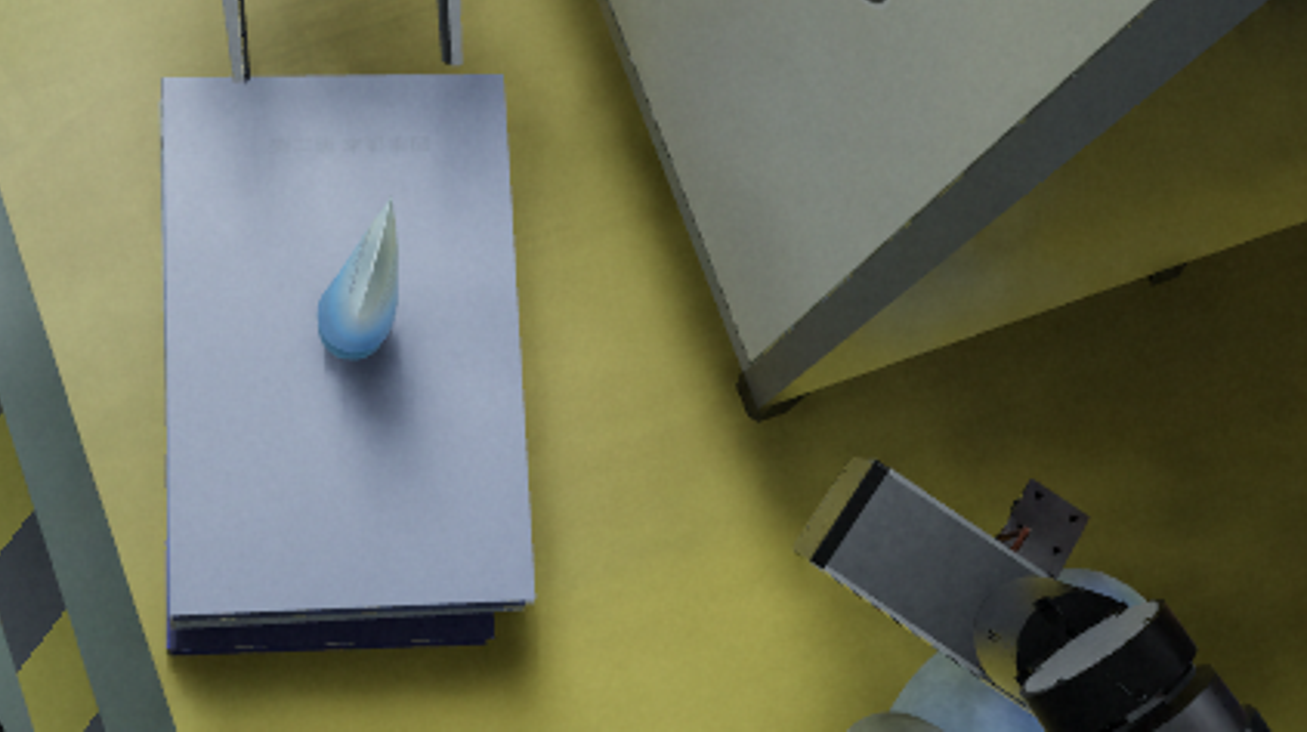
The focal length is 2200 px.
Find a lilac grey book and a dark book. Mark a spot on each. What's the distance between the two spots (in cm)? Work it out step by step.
Lilac grey book: at (295, 495), depth: about 97.6 cm
Dark book: at (440, 625), depth: about 103.4 cm
Difference across the image: about 9.4 cm
Depth difference = 103.4 - 97.6 = 5.8 cm
Distance = sqrt(difference across the image^2 + depth difference^2) = sqrt(9.4^2 + 5.8^2) = 11.0 cm
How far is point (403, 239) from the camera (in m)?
1.017
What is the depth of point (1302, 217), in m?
1.038
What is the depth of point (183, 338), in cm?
99.1
